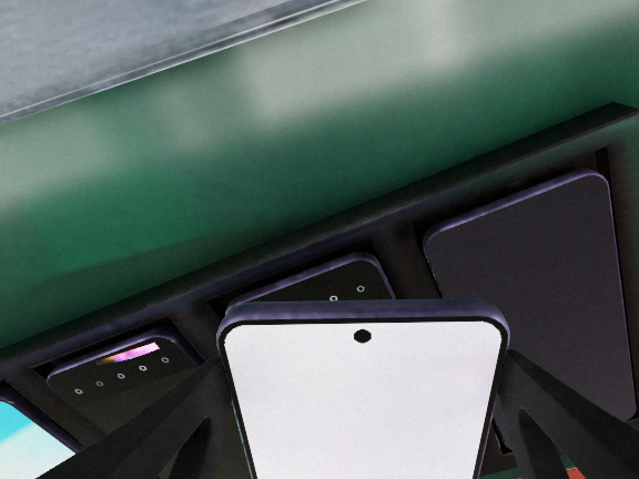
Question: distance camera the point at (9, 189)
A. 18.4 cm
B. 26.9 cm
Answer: A.

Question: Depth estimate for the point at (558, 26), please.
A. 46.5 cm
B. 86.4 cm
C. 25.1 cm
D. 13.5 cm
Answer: D.

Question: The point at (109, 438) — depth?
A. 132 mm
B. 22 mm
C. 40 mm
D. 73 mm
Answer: D.

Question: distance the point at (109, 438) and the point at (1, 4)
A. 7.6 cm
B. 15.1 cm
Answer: B.

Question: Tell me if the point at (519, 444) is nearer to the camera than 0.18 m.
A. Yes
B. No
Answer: A.

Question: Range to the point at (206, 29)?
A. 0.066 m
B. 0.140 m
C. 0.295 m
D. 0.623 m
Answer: B.

